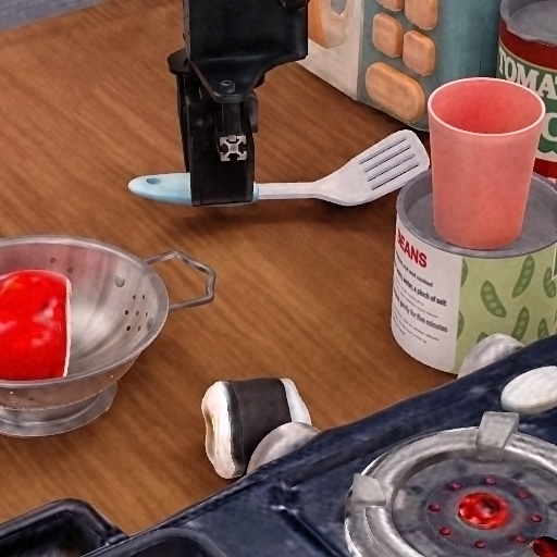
Between the spatula near (330, 188) and the pink cup near (466, 206), the more distant from the lens is the spatula.
Point (44, 481) is at a depth of 698 millimetres.
Point (273, 324) has a depth from the camera of 775 millimetres.
The depth of point (199, 217) is 838 millimetres.
Looking through the camera, the silver bowl near (123, 272) is about 747 millimetres away.
The offset in depth of point (350, 220) relative to point (157, 298) is 113 millimetres.
Point (0, 175) lies at roughly 864 millimetres from the camera.
Relative to the camera, point (376, 38) sits at a depth of 883 millimetres.
